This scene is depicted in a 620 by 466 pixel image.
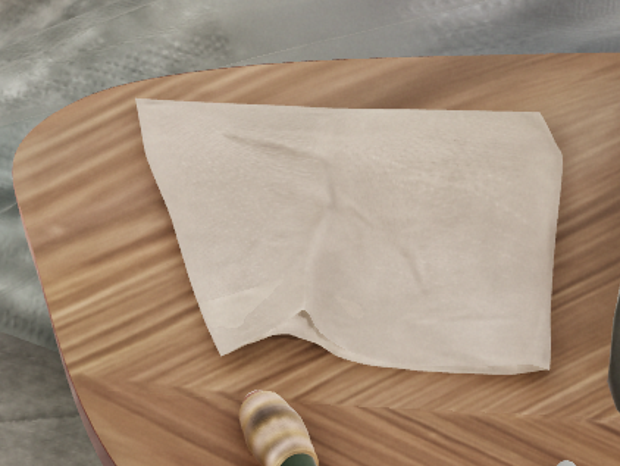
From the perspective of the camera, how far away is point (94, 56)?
2.074 m

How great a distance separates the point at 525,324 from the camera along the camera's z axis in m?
1.243

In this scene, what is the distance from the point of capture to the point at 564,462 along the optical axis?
1.181 meters

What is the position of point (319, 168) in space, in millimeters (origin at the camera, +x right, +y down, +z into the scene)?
(3, -21, 1299)

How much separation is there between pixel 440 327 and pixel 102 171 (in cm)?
14.0

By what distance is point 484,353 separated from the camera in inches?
48.55

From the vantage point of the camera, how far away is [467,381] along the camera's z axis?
1.226 m

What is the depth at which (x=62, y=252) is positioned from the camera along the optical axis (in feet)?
4.181

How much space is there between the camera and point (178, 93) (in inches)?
53.32

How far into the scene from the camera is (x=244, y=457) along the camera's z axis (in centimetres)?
119.0

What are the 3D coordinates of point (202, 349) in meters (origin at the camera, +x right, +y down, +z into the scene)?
(-0.034, 0.036, 1.234)

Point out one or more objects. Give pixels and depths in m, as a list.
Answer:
- crumpled paper (463, 285): 1.256 m
